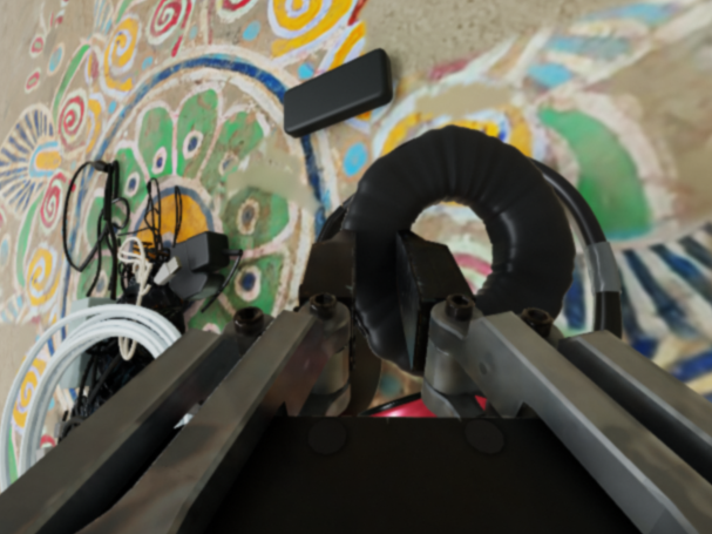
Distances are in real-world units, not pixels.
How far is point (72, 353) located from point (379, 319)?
0.33 m

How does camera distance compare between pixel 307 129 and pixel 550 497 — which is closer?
pixel 550 497

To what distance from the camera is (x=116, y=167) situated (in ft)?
1.47

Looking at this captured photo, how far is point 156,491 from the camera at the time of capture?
0.03 metres

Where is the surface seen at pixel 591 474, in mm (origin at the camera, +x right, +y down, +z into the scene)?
(26, 22, 40)

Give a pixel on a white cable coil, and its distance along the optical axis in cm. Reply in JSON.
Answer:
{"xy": [42, 389], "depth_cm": 32.6}

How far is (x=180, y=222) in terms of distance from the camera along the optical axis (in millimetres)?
369

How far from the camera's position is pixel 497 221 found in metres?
0.12

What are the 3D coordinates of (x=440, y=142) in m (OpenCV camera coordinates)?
(0.029, -0.043, 0.117)

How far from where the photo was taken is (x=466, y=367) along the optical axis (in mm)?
62

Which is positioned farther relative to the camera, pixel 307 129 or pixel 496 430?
pixel 307 129

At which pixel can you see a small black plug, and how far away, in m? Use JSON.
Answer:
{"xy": [196, 255], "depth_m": 0.326}

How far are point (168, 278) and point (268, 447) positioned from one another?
32.2cm

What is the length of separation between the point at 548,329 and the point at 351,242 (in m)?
0.05

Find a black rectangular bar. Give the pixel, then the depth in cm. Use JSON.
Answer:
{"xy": [324, 99], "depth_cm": 27.9}

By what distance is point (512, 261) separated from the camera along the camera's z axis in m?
0.12

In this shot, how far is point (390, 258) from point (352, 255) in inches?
1.03

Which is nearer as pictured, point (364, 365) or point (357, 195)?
point (357, 195)

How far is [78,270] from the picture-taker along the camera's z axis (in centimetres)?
46.8

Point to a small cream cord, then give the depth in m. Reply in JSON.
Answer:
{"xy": [141, 276], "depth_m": 0.337}

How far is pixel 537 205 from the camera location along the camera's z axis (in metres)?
0.12
